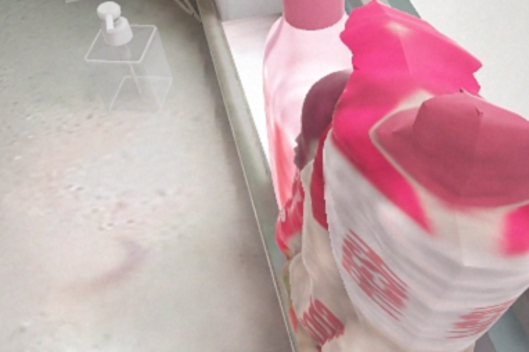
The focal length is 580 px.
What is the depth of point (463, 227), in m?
0.207
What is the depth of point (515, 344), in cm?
36.4
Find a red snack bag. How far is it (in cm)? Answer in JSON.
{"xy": [373, 218], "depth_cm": 23.0}
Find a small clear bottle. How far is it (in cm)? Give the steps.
Pixel: (139, 90)
Edges: (88, 69), (169, 69)
Apparent size = 169 - 88 = 81 px
Actual size ≈ 9.2 cm
Depth = focal length · actual size / apparent size = 580 · 9.2 / 81 = 65.9 cm
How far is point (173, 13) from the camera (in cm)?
76.5
